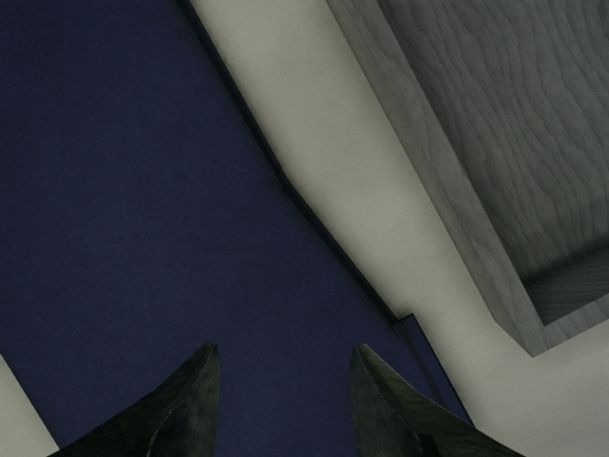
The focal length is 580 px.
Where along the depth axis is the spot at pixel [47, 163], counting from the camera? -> 8 inches
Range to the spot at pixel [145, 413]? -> 4 inches
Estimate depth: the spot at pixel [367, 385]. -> 5 inches
